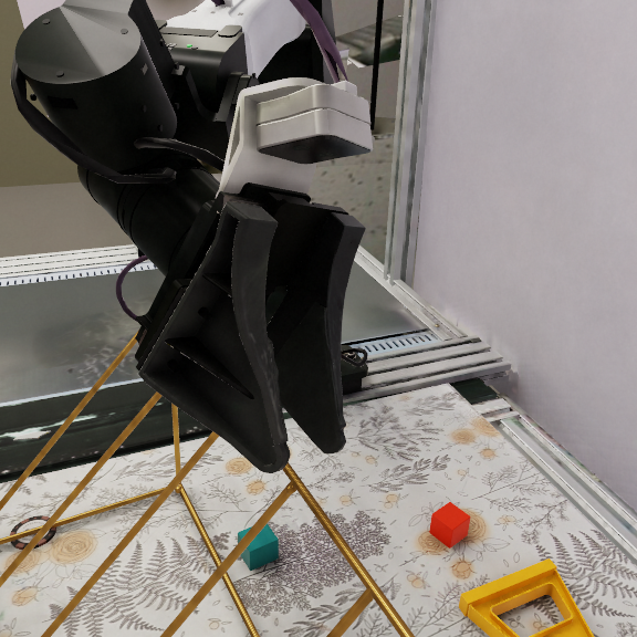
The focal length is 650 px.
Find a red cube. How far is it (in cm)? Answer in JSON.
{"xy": [449, 531], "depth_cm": 60.6}
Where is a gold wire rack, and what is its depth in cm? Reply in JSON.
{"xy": [397, 620], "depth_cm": 30.0}
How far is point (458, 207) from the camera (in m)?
1.00
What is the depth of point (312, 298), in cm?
35.1
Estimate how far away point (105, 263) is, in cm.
114.9
